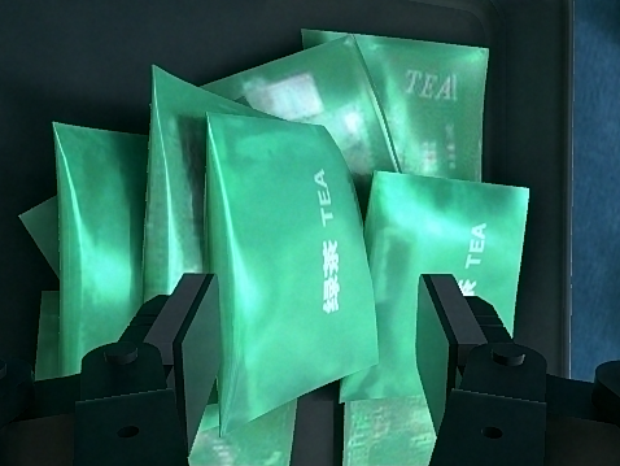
the spot at pixel (x=249, y=435) depth estimate - 27 cm.
the spot at pixel (x=222, y=399) vs the spot at pixel (x=484, y=234) closest - The spot at pixel (x=222, y=399).
farther object (the spot at pixel (x=433, y=38) | the spot at pixel (x=598, y=416)) - The spot at pixel (x=433, y=38).
the spot at pixel (x=598, y=416) / the spot at pixel (x=371, y=229) distance - 18 cm.
the spot at pixel (x=371, y=229) camera distance - 28 cm.
the spot at pixel (x=52, y=69) z distance from camera - 24 cm.
true distance the spot at pixel (x=222, y=399) to the spot at pixel (x=249, y=435) - 6 cm.
